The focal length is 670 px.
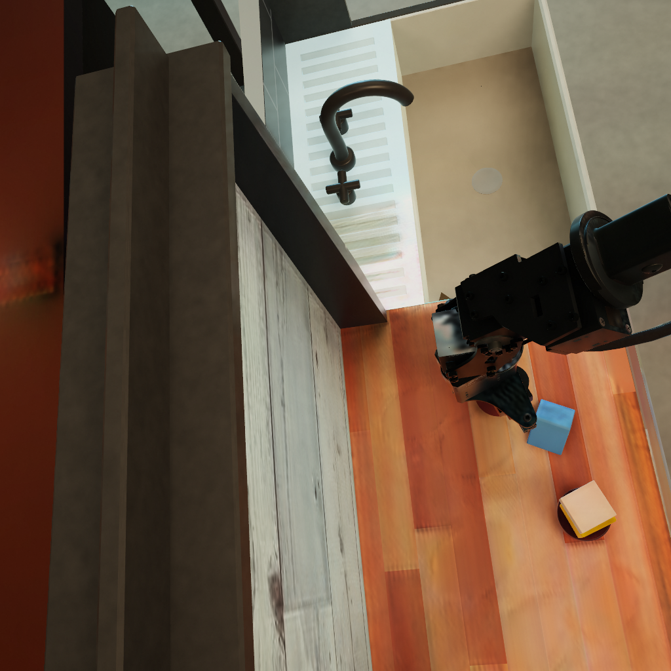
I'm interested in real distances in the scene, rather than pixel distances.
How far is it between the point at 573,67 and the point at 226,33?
2.202 ft

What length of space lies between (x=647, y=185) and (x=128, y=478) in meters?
1.179

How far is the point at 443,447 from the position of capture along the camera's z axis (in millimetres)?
583

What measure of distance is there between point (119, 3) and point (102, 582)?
1.713m

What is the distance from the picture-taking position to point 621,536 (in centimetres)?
53.1

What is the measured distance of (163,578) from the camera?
22.5 cm

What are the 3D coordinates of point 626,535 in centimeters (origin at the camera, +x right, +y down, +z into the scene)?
(23.1, 15.9, 53.0)

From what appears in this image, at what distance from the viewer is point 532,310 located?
0.330 metres

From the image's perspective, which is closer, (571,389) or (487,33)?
(571,389)

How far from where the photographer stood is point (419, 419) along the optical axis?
596 millimetres

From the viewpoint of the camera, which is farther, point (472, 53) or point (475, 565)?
point (472, 53)

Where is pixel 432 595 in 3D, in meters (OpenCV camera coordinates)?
(0.080, 0.214, 0.549)

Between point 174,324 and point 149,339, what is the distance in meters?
0.021

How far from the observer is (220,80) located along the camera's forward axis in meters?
0.293

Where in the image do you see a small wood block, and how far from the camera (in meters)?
[587,504], 0.489 meters

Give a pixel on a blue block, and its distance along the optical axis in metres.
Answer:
(555,430), 0.551 metres

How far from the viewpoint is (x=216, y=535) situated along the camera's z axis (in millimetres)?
232

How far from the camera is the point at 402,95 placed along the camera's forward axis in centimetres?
59.4
